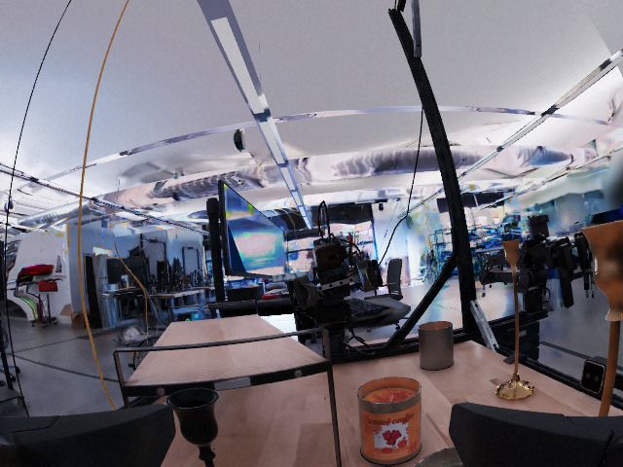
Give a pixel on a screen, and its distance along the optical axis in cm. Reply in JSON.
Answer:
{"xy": [254, 237], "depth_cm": 137.7}

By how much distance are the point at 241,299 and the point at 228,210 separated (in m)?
0.34

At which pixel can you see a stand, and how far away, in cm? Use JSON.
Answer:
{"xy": [221, 352], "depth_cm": 32.0}

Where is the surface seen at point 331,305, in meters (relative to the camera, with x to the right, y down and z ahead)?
(0.047, 0.170, 0.671)

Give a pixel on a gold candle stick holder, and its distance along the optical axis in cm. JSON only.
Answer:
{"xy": [511, 251], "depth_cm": 35.4}

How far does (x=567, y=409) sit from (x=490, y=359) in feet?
0.86

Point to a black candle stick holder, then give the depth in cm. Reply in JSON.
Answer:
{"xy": [196, 424], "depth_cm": 13.1}

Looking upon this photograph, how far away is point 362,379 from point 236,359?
0.35 m

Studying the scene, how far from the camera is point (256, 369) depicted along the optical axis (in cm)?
25.6

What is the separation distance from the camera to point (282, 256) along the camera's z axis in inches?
76.95

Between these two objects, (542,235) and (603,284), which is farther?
(542,235)

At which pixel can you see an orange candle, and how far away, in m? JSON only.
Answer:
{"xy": [382, 435], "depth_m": 0.258}

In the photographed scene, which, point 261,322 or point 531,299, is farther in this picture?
point 531,299

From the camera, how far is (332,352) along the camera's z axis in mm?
663

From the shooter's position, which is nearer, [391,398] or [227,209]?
[391,398]

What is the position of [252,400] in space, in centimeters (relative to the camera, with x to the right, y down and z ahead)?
(-11.1, 31.4, 48.1)

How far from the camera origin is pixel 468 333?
653mm

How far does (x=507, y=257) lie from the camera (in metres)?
0.36

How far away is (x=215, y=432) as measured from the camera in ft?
0.45

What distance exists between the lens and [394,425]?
0.839ft

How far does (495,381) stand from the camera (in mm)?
390

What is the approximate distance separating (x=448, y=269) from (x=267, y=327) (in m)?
0.47
